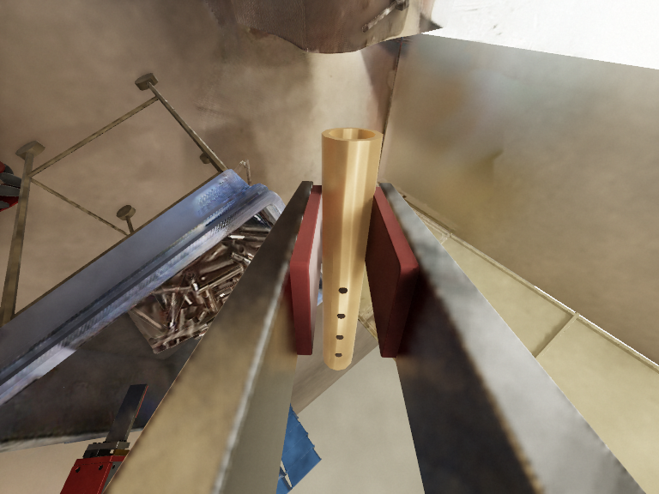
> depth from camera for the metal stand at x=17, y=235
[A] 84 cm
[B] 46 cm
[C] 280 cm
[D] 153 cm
B
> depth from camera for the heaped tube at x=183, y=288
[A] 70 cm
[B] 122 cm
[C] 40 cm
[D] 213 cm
C
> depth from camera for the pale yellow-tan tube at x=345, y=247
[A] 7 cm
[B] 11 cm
A
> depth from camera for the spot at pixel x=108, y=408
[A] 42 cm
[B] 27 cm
A
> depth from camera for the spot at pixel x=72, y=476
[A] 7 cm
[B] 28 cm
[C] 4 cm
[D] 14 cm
B
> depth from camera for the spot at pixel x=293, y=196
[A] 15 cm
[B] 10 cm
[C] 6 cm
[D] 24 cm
C
